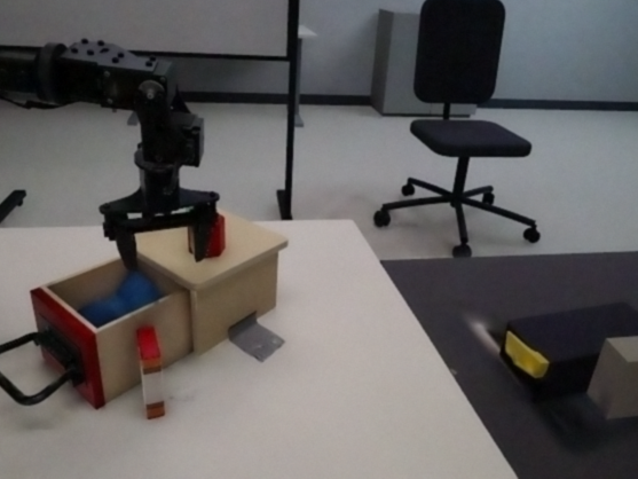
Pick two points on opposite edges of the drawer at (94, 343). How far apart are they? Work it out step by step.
Real span ≈ 14.3 cm
Edges: (56, 279), (124, 392)
Apparent span = √((124 - 56)² + (392 - 279)²) = 132 px
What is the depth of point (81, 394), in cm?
52.5
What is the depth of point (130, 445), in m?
0.476
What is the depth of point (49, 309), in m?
0.515
